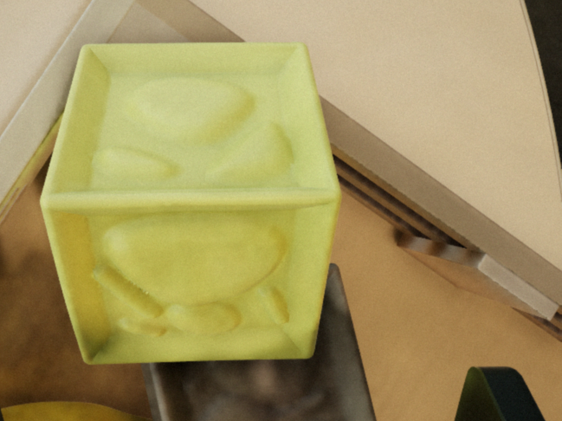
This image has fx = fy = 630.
I need to move sideways to line up with the yellow green block located at <190, 191>, and the move is 0.7 cm to the left.
In the left-right direction, the spot at pixel <309, 110> is displaced from the claw by 1.7 cm to the right.
For the fingertips to be even with the yellow green block located at <190, 191>, the arm must advance 1.6 cm.
In the pointing direction, the distance still to close between the jaws and the spot at pixel <309, 110> is 4.1 cm.
